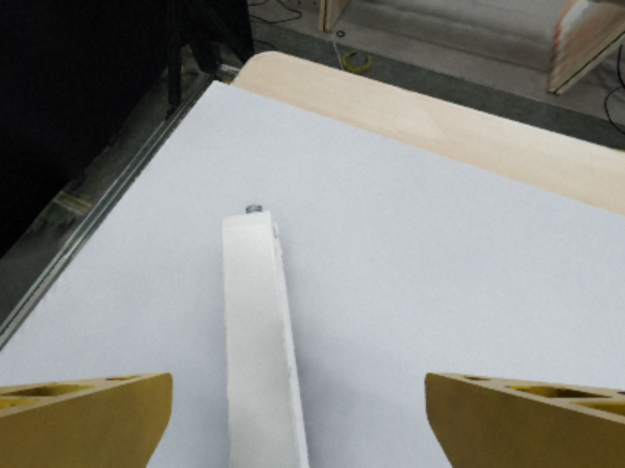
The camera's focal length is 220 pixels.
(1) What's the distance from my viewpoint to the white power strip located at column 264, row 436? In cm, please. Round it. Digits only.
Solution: 9
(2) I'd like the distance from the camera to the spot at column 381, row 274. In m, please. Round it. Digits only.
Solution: 0.18
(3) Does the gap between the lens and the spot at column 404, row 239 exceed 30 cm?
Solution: Nope
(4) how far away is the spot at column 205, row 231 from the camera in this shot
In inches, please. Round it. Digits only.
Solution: 7
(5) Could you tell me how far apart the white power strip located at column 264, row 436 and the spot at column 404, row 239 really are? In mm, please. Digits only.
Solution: 162
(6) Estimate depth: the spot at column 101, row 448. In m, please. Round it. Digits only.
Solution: 0.04
